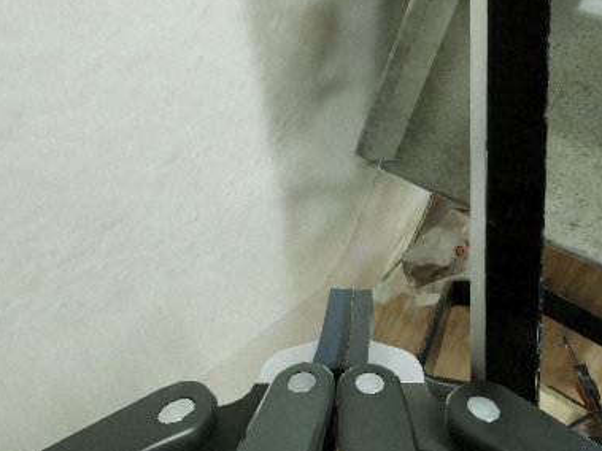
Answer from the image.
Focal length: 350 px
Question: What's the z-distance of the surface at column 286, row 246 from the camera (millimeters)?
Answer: 324

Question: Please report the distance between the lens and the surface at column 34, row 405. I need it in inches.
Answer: 7.1

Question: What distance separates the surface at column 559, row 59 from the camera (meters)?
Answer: 0.317

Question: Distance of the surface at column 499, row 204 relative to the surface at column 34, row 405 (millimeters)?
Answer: 220

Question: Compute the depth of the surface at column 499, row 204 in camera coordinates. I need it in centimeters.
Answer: 13.8

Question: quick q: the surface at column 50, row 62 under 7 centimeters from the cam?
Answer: Nope.

